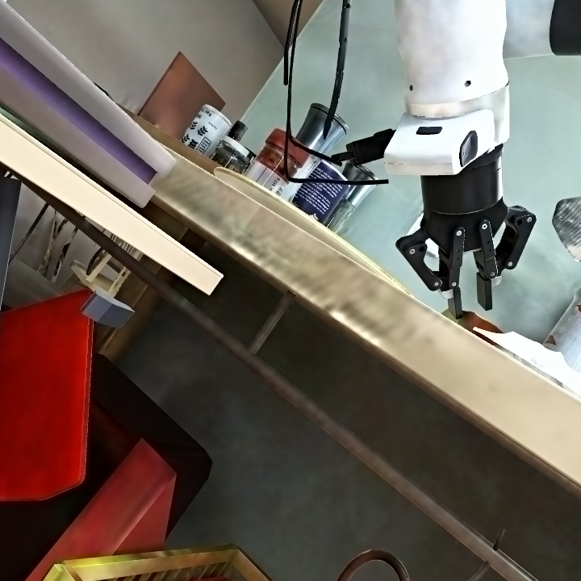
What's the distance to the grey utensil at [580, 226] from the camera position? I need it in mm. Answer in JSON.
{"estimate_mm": 744}
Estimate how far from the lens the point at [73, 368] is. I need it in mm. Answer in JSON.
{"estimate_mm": 589}
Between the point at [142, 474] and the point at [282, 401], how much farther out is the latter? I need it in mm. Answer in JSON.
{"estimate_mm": 380}
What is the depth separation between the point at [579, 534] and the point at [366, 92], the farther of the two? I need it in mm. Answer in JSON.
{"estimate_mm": 347}
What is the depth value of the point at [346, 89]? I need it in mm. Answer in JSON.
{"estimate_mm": 1169}
